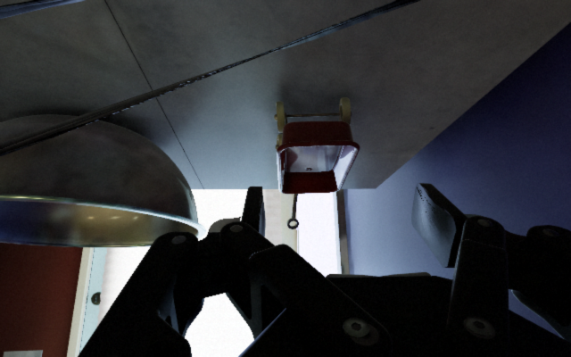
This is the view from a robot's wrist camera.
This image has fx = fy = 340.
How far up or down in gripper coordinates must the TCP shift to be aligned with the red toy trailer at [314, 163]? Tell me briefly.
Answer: It's 0.017 m down in the gripper's frame.
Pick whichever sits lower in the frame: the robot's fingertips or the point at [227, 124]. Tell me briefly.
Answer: In the frame, the robot's fingertips appear lower than the point at [227, 124].
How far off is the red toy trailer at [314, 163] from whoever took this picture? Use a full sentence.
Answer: The range from the camera to the red toy trailer at [314, 163] is 0.278 m.
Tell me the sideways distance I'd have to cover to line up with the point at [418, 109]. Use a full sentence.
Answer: Seen from the wrist camera, the point at [418, 109] is offset from the fingertips by 0.075 m right.
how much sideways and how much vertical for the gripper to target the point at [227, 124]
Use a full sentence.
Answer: To aim the arm at the point at [227, 124], jog it 0.067 m left and 0.015 m up.
